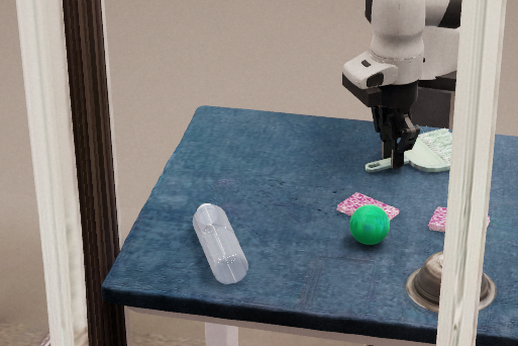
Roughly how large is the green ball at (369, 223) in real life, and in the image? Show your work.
Physical size ≈ 6.4 cm
Edge pixels: (369, 204), (369, 244)
Size in the image = 244 - 204 = 40 px
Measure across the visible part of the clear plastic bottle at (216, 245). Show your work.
Physical size ≈ 5.5 cm
Edge pixels: (204, 251), (236, 237)
Size in the image = √((236 - 204)² + (251 - 237)²) = 35 px
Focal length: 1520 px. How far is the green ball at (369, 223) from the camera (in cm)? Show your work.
Depth = focal length · physical size / size in the image = 1520 · 6.4 / 40 = 243.2 cm
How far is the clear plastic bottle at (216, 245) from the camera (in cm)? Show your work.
Depth = focal length · physical size / size in the image = 1520 · 5.5 / 35 = 238.9 cm
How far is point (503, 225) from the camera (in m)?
2.490
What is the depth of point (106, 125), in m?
2.325
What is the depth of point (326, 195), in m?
2.563
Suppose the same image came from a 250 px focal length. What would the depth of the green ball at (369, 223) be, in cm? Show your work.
Depth = focal length · physical size / size in the image = 250 · 6.4 / 40 = 40.0 cm
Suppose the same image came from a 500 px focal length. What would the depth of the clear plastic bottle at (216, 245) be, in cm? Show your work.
Depth = focal length · physical size / size in the image = 500 · 5.5 / 35 = 78.6 cm
